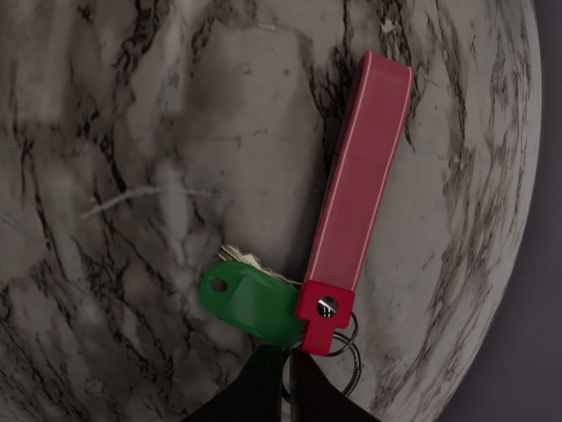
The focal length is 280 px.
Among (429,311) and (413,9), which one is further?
(429,311)

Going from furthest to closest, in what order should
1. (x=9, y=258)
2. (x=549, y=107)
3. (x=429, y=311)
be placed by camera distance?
1. (x=549, y=107)
2. (x=429, y=311)
3. (x=9, y=258)

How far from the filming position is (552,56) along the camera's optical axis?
212mm

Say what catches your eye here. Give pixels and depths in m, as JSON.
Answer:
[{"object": "pink keyring", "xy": [346, 242], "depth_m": 0.088}]

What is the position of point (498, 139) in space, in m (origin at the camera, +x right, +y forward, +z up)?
(0.168, 0.166, 0.055)

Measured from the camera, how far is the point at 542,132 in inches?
10.02

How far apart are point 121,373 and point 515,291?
0.471 metres

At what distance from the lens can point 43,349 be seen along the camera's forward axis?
0.068m

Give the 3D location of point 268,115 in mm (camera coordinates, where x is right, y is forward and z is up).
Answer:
(-4, 86, 30)

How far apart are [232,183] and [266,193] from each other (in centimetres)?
1.2

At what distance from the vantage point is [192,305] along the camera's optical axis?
0.091 metres

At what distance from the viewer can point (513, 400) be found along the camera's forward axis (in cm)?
26.9

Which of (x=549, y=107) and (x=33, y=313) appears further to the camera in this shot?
(x=549, y=107)

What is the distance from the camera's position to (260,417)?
4.2cm

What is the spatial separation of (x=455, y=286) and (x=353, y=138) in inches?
6.80

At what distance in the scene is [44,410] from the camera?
0.070 metres

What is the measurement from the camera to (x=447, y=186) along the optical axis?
14.2 centimetres

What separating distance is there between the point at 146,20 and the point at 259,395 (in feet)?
0.327
